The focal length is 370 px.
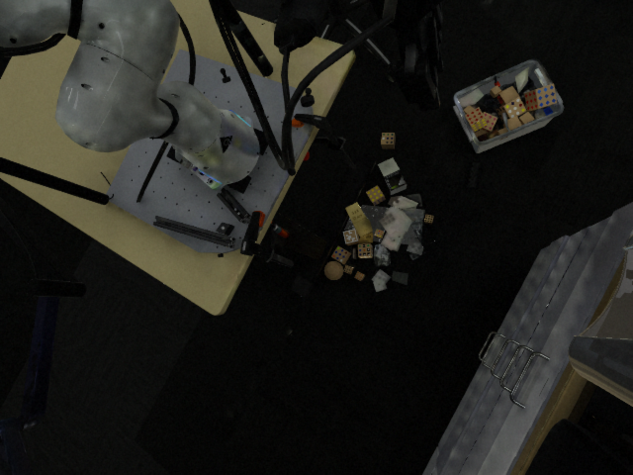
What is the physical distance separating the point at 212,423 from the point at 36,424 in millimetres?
1311

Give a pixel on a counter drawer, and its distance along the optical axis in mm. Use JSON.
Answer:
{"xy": [579, 306], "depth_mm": 681}

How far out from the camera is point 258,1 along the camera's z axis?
1.955 metres

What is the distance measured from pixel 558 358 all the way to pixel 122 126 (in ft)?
2.638

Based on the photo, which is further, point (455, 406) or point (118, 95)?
point (455, 406)

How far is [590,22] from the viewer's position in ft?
4.820

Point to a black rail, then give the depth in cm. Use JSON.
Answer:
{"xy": [236, 205], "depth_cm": 86.8}

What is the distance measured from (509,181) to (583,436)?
1.189 meters

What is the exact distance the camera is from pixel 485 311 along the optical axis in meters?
1.408

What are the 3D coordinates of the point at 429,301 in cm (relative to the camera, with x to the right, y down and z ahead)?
(44.9, 25.3, 147.0)

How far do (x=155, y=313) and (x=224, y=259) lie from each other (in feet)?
3.726

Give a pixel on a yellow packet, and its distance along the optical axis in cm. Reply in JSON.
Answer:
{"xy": [353, 209], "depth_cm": 152.3}

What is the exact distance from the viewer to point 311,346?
1.577 m

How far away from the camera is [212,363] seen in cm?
169.5

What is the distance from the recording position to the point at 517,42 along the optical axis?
1539mm

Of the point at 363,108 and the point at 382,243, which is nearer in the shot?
the point at 382,243

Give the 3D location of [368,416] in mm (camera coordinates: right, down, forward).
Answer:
(205, 706, 1465)

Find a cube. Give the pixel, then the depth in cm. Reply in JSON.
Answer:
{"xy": [548, 91], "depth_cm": 131.4}

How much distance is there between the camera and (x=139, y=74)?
522 millimetres

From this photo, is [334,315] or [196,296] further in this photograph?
[334,315]

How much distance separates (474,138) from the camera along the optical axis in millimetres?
1385
